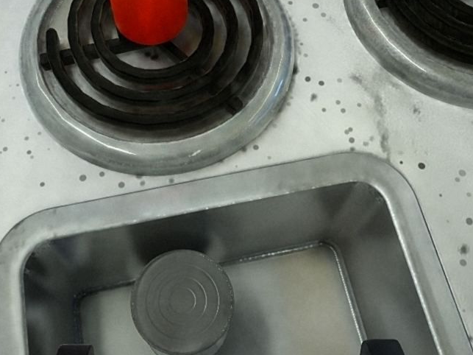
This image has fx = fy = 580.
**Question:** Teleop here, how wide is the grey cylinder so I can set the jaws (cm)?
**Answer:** 5 cm

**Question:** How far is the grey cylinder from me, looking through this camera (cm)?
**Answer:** 25 cm

